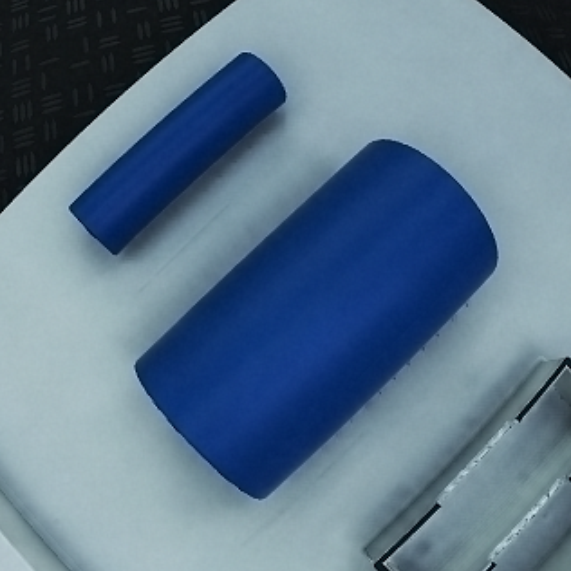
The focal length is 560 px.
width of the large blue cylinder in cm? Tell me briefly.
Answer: 3.0 centimeters, roughly.
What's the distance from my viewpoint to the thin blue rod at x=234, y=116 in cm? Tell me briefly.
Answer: It's 10.5 centimeters away.
